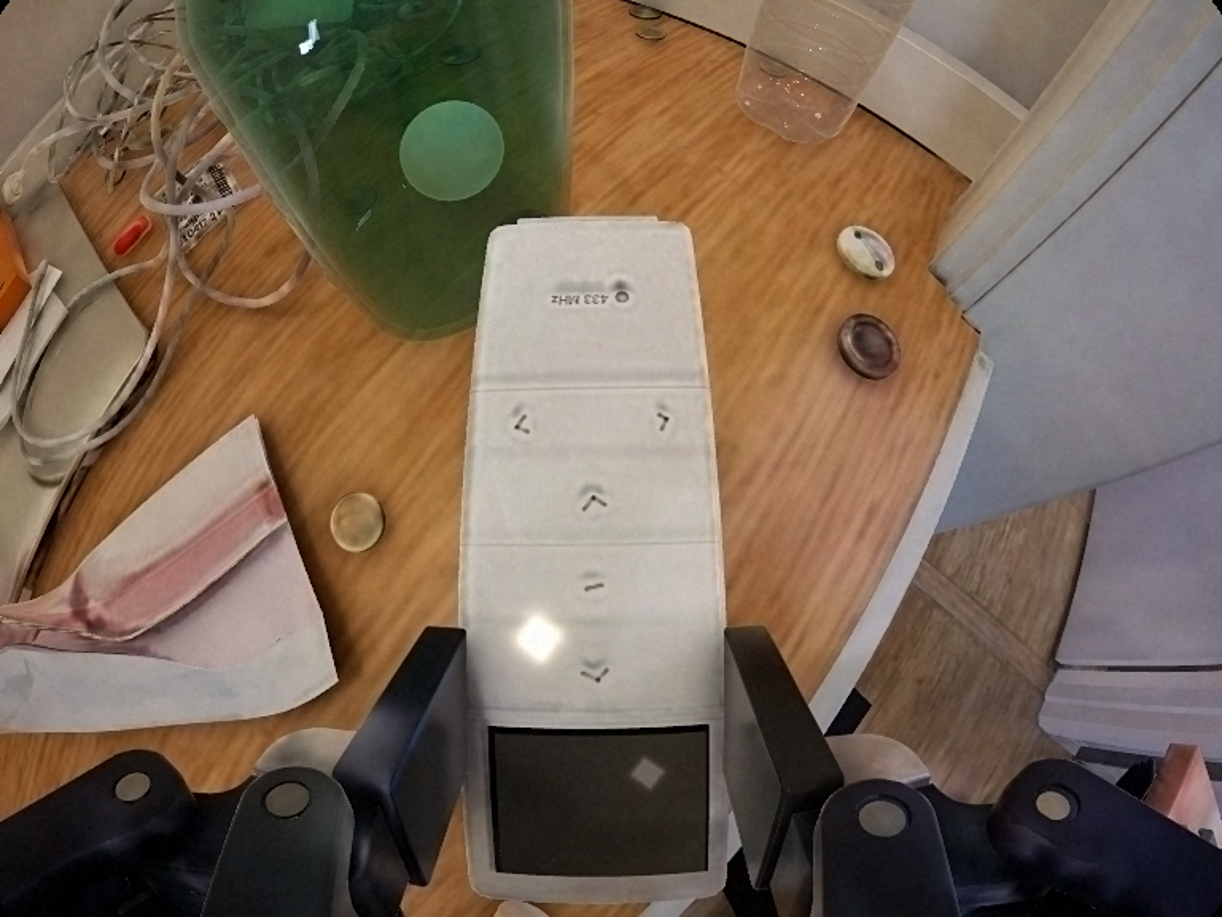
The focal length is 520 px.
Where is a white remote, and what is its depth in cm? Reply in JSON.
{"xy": [567, 472], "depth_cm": 8.5}
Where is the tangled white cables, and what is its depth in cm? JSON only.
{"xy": [226, 204], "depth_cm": 12.6}
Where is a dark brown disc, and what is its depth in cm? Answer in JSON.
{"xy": [875, 354], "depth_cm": 18.0}
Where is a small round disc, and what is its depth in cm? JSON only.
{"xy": [363, 513], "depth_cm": 15.5}
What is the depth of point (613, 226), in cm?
10.1
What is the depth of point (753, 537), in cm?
16.3
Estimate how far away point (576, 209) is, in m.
0.195
